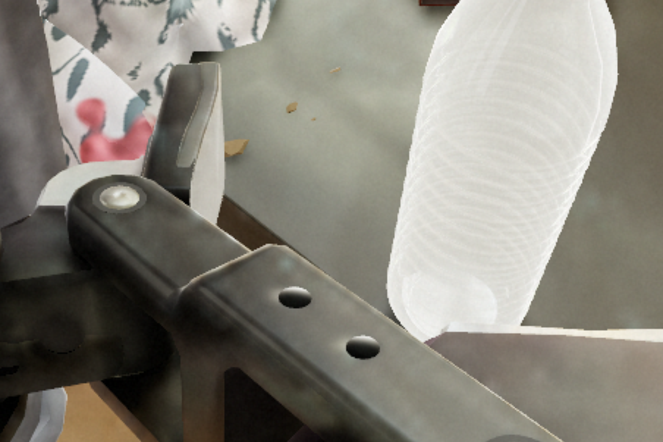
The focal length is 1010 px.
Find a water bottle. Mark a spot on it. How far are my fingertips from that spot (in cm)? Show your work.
Where the fingertips would meet: at (485, 93), depth ≈ 16.9 cm
Water bottle: at (514, 85), depth ≈ 29.3 cm
Ahead = object depth − fingertip depth = 29.3 − 16.9 = 12.4 cm
Right of the fingertips ≈ 2.8 cm
Down from the fingertips ≈ -2.2 cm
Straight-line distance = √(ahead² + right² + down²) = √(12.4² + 2.8² + (-2.2)²) = 12.9 cm
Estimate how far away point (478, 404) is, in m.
0.081
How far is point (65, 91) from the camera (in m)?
0.487
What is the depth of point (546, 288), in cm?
44.6
